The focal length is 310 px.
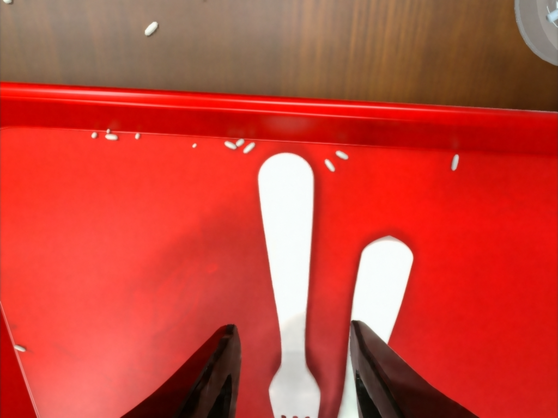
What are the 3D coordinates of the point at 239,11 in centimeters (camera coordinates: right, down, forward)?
(-1.4, -6.9, 10.7)

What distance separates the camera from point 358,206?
12.6cm

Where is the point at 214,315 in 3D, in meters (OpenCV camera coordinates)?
(-0.031, 0.053, 0.150)

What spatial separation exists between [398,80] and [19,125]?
0.15 meters

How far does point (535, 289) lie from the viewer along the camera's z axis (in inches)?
5.41

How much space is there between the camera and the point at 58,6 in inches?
4.27

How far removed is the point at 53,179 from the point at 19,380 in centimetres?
12.5

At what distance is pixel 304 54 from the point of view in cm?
11.1

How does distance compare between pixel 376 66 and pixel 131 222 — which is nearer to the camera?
pixel 376 66

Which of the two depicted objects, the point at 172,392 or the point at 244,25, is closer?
the point at 172,392

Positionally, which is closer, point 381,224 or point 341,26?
point 341,26

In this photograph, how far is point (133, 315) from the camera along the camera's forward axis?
0.15 meters

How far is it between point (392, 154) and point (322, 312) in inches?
3.15

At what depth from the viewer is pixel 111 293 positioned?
14.7cm

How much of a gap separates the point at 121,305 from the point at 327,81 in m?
0.14

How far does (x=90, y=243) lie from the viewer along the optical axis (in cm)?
13.7

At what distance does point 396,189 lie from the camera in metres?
0.12
